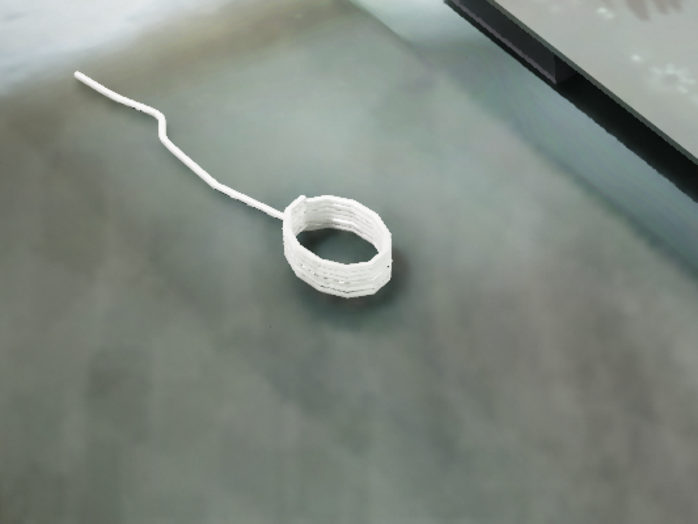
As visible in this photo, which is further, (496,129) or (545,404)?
(496,129)

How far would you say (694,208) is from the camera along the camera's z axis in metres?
0.395

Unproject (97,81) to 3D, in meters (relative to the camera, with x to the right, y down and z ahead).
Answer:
(-0.050, -0.036, 0.434)

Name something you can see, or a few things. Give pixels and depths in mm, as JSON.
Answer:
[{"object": "wire coil", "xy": [316, 215], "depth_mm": 391}]

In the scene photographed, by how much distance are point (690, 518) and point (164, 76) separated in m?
0.153

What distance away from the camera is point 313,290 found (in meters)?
0.382

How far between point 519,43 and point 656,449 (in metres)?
0.109

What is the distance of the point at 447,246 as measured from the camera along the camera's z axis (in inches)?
15.33

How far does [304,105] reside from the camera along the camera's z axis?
0.425m

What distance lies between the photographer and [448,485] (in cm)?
34.4

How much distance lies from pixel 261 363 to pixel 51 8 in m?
0.121

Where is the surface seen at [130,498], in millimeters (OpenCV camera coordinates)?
(-34, 37, 344)

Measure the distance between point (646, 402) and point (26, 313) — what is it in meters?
0.108

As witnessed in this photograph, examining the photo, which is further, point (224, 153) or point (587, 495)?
point (224, 153)

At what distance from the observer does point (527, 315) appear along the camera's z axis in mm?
374

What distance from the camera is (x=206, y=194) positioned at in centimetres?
40.4

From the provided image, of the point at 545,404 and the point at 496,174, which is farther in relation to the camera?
the point at 496,174

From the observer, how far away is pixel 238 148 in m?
0.415
